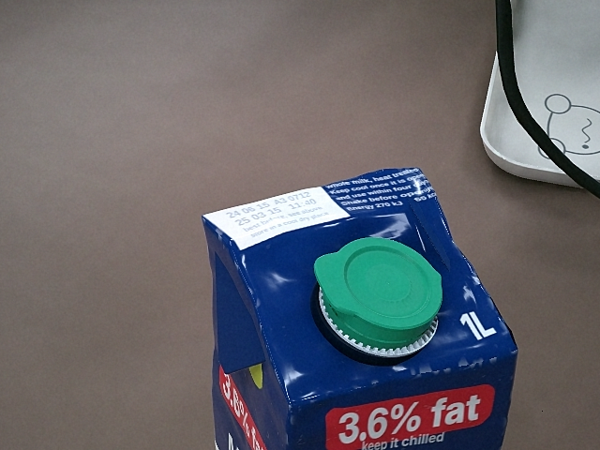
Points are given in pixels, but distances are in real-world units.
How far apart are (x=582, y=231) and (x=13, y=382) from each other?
310 millimetres

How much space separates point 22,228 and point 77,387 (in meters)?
0.120

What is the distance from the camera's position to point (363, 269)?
0.334 metres

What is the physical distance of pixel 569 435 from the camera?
0.559m

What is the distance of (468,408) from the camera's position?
1.156ft

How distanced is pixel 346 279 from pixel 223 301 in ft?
0.144

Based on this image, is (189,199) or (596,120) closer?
(189,199)

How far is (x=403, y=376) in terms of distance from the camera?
13.05 inches

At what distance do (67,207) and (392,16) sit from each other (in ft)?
0.899

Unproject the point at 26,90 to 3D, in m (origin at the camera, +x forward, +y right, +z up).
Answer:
(0.751, -0.168, 0.083)

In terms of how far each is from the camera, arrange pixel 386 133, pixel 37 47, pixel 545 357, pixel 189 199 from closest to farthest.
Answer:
pixel 545 357
pixel 189 199
pixel 386 133
pixel 37 47

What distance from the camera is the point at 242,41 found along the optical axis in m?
0.794

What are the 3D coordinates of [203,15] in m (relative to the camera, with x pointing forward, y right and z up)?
(0.817, -0.064, 0.140)

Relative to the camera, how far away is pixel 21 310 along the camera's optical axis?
61.2 centimetres

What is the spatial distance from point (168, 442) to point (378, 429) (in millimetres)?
228

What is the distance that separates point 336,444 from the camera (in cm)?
34.1

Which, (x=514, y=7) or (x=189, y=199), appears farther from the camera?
(x=514, y=7)

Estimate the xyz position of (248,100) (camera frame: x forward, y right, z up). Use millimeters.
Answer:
(746, -31, 76)

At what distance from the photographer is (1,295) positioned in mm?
620

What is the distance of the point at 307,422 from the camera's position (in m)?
0.329

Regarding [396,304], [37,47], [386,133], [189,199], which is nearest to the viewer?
[396,304]

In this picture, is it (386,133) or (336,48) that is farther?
(336,48)

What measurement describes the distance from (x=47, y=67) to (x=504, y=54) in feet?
1.098
